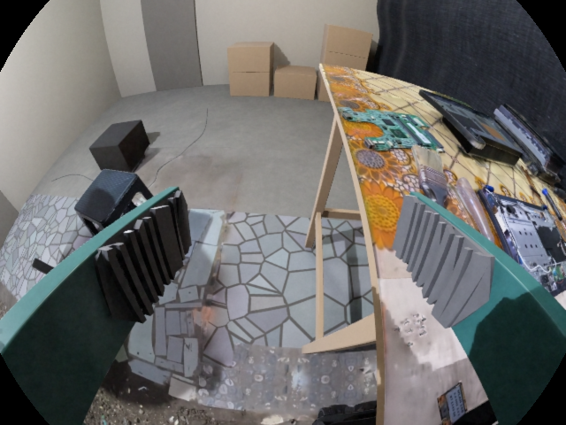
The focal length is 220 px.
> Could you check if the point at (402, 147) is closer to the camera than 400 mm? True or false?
True.
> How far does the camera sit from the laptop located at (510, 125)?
362 mm.
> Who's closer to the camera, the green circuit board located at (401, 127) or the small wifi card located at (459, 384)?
The small wifi card.
